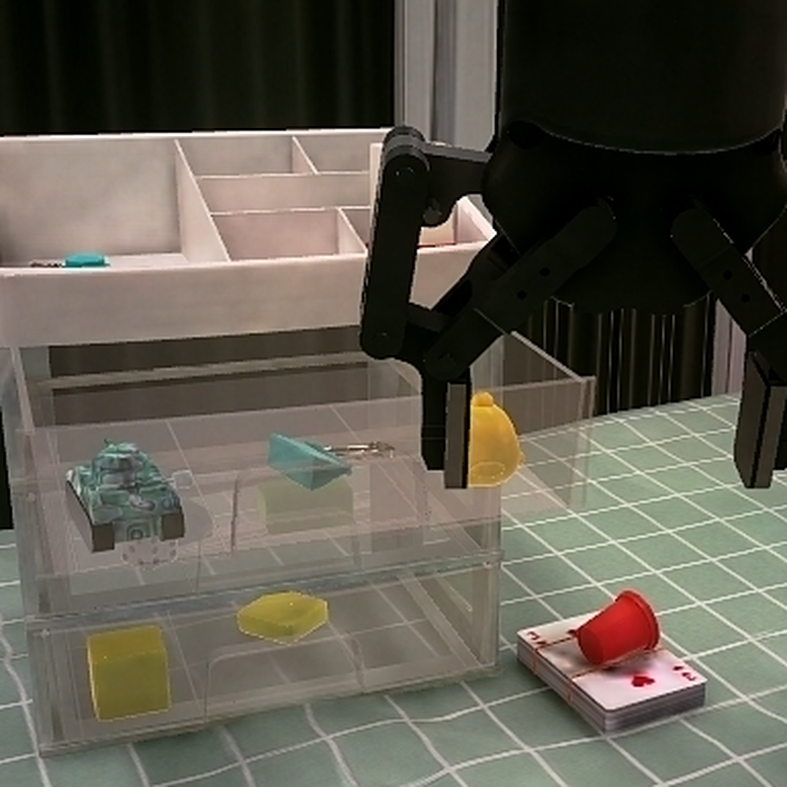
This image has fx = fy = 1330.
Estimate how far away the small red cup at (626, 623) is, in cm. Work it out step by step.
Actual size: about 3.8 cm
Edges: (576, 638), (654, 615)
Size in the image = sqrt((654 - 576)^2 + (638 - 615)^2) = 81 px
Depth = focal length * actual size / size in the image = 1330 * 3.8 / 81 = 62.4 cm
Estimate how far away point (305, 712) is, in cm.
59.8
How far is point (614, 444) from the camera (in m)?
0.960
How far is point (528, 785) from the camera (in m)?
0.547
